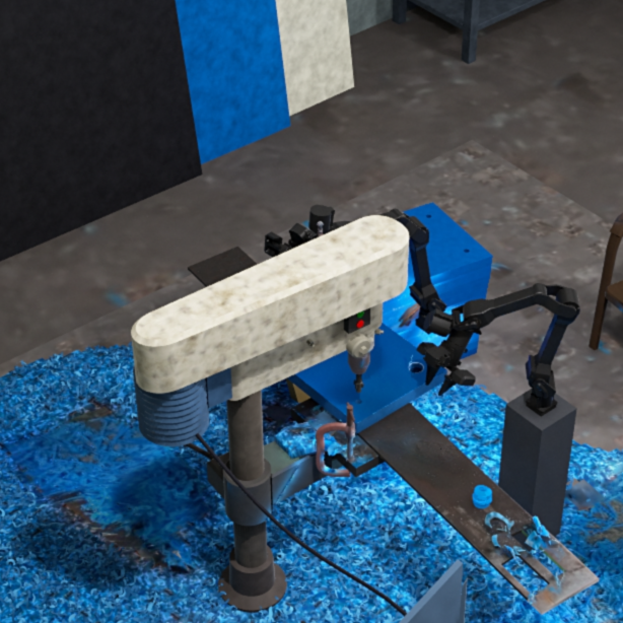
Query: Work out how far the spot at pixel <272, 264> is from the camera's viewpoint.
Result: Around 3.97 m.
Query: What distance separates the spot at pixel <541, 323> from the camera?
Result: It's 5.64 m away.
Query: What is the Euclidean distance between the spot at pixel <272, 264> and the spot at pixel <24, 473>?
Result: My estimate is 1.48 m.
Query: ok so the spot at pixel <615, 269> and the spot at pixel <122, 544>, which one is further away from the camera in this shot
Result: The spot at pixel <615, 269>.
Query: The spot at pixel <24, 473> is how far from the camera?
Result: Somewhere near 5.04 m.
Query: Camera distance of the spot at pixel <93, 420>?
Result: 5.22 m from the camera.
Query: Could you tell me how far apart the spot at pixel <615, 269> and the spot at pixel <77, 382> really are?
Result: Straight line: 2.01 m.
